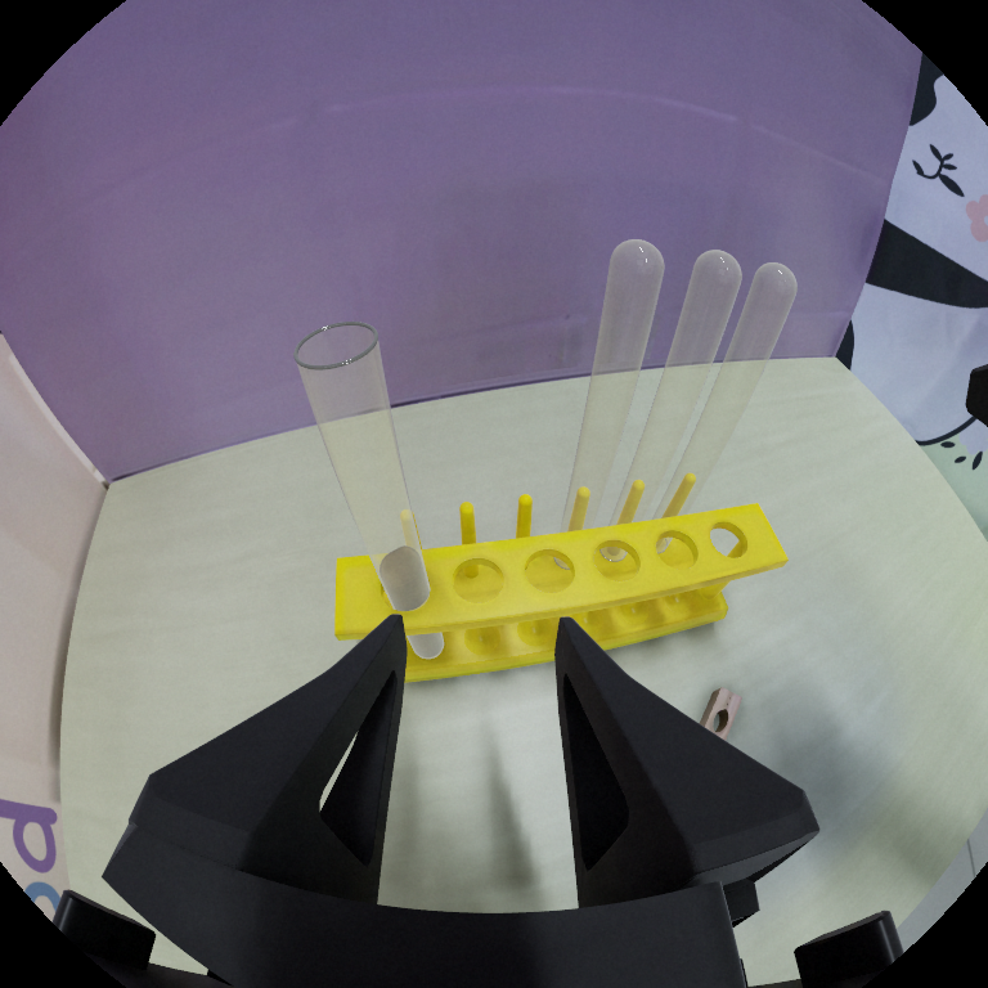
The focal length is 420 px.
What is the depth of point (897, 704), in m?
0.198
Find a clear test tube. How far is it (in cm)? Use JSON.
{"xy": [387, 522], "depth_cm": 12.4}
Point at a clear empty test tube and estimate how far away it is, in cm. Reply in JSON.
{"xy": [619, 380], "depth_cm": 15.4}
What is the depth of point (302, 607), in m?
0.267
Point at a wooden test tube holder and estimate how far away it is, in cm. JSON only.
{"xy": [721, 697], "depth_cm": 21.5}
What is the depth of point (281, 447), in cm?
36.4
